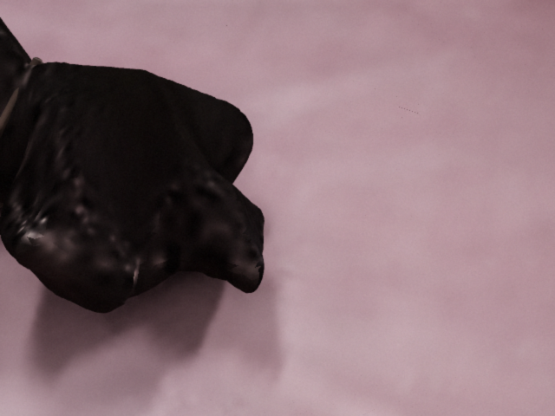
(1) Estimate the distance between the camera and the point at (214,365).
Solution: approx. 57.0 cm
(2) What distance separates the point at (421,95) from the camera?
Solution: approx. 63.1 cm
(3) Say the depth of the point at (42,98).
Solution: approx. 57.1 cm
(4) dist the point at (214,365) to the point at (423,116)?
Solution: approx. 10.6 cm
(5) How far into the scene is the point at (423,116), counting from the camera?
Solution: approx. 62.6 cm
